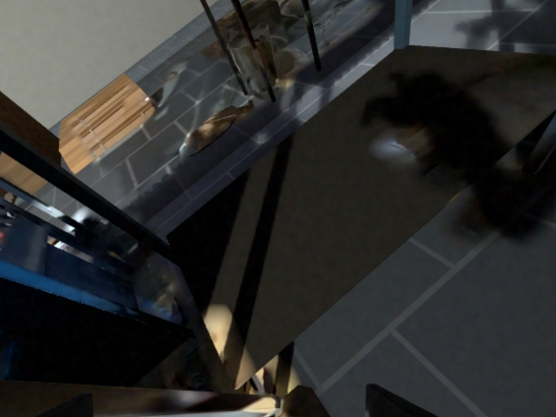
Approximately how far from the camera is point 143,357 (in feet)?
2.809

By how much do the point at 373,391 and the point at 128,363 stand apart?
1094mm

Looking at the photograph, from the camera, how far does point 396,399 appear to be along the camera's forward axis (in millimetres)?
72

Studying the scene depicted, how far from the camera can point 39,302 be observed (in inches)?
19.74

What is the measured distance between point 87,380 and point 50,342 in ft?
0.909

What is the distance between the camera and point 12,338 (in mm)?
503

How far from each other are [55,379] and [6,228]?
52.1 centimetres

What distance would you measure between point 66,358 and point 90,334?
0.345 feet

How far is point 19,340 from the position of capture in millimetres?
504

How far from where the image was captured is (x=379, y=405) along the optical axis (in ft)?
0.251

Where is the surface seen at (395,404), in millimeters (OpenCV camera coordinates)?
(29, 52, 69)

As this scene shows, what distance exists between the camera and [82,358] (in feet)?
2.209

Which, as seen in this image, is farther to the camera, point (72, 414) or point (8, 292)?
point (8, 292)

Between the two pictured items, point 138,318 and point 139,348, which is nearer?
point 138,318

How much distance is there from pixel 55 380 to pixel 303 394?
2.539 ft

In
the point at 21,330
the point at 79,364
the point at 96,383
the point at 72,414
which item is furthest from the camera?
the point at 96,383

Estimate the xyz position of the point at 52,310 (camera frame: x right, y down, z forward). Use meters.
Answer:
(-0.588, 0.264, 0.532)

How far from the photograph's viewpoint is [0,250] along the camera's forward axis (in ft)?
2.022

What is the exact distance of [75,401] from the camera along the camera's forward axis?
0.062m

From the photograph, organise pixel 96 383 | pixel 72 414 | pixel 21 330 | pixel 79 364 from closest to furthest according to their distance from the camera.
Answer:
pixel 72 414, pixel 21 330, pixel 79 364, pixel 96 383

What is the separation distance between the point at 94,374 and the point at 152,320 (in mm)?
282

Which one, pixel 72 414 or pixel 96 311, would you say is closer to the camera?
pixel 72 414

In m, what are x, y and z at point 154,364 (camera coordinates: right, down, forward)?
(-0.530, 0.652, 0.927)
